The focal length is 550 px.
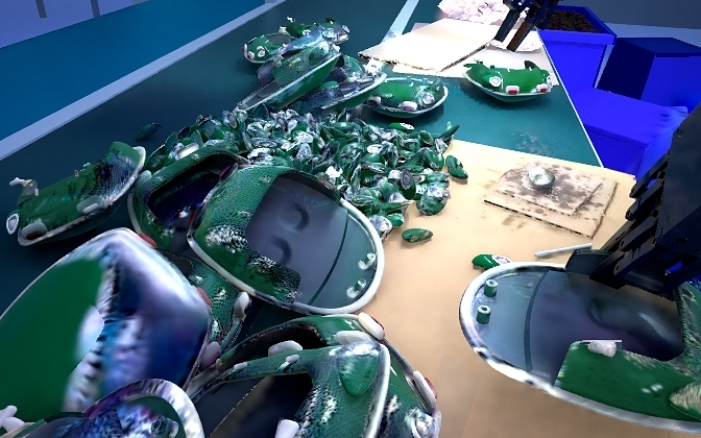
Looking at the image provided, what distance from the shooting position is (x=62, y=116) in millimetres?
875

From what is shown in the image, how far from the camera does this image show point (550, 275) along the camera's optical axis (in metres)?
0.419

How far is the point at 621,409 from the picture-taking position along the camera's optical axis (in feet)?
1.014

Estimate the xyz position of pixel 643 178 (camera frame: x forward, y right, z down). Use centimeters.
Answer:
(36.1, 19.4, -2.7)

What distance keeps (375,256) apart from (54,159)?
1.643 ft

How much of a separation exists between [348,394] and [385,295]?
0.249m

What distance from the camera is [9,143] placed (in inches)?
30.69

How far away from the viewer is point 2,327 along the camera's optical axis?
0.360 metres

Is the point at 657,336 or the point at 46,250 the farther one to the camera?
the point at 46,250

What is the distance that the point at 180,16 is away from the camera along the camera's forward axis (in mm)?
1588

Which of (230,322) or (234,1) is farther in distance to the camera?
(234,1)

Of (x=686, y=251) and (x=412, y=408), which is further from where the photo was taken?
(x=412, y=408)

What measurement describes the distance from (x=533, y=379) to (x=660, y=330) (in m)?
0.113

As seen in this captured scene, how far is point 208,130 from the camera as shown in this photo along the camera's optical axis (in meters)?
0.679

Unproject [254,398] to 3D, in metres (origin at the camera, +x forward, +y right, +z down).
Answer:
(0.351, -0.062, 0.115)

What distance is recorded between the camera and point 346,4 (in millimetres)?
1835

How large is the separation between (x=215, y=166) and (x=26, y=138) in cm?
37.9
